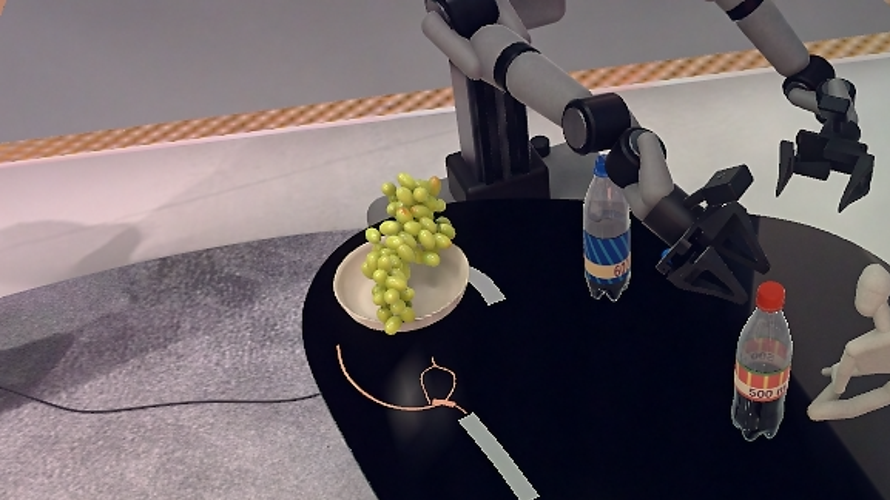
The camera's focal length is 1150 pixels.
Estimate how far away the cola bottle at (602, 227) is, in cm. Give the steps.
Real size ~ 6.2 cm
Endpoints: (583, 228), (629, 226)
Size in the image = sqrt((629 - 583)**2 + (228 - 226)**2) = 46 px
Distance from the camera = focal length * real size / size in the image = 1150 * 6.2 / 46 = 155.0 cm
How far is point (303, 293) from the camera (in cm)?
229.4
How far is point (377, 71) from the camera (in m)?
2.863
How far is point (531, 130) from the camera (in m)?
2.629
